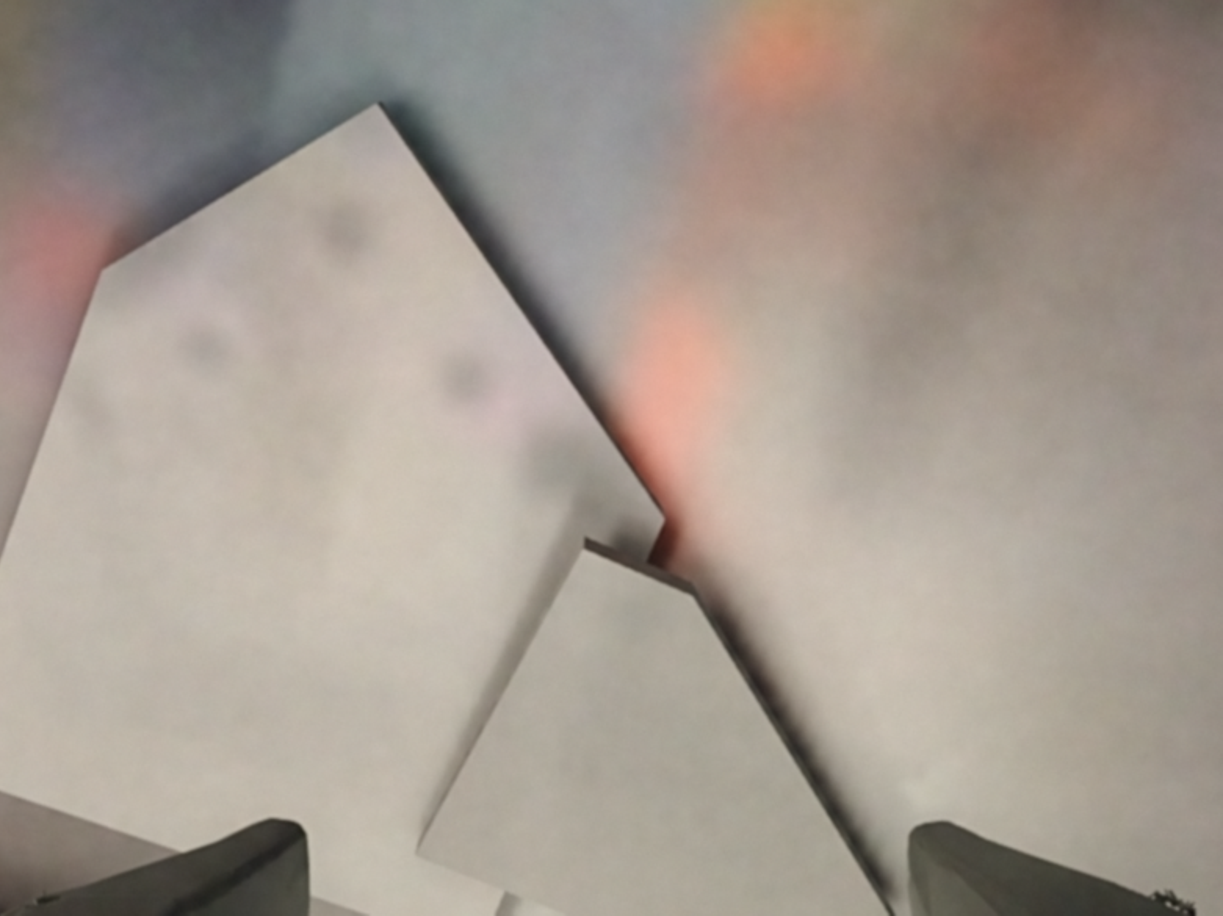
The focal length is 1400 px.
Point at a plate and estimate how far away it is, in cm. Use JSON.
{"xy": [658, 749], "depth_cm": 16.0}
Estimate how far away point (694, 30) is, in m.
0.145
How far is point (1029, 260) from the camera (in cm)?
15.2
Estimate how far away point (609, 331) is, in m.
0.155
